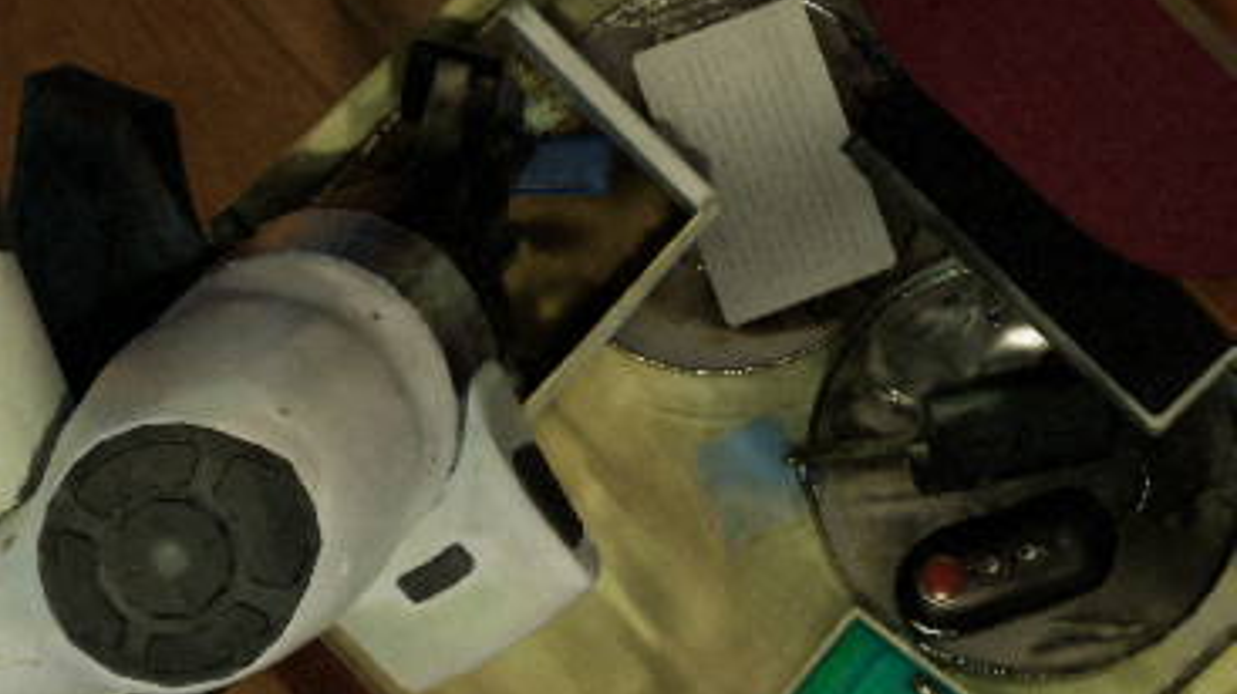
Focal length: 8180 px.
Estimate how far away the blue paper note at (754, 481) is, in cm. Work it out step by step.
True span ≈ 3.1 cm
Edge pixels: (731, 427), (773, 525)
Span in pixels = √((773 − 731)² + (525 − 427)²) = 107 px
Distance = focal length × true span / span in pixels = 8180 × 3.1 / 107 = 237.0 cm
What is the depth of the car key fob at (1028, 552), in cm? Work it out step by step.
True span ≈ 3.3 cm
Edge pixels: (1006, 505), (1055, 609)
Span in pixels = √((1055 − 1006)² + (609 − 505)²) = 115 px
Distance = focal length × true span / span in pixels = 8180 × 3.3 / 115 = 234.7 cm
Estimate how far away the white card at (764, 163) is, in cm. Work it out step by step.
True span ≈ 8.6 cm
Edge pixels: (713, 23), (813, 296)
Span in pixels = √((813 − 713)² + (296 − 23)²) = 291 px
Distance = focal length × true span / span in pixels = 8180 × 8.6 / 291 = 241.7 cm
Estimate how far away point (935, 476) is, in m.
2.378
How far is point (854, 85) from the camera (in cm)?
241.6
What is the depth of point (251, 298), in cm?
212.7
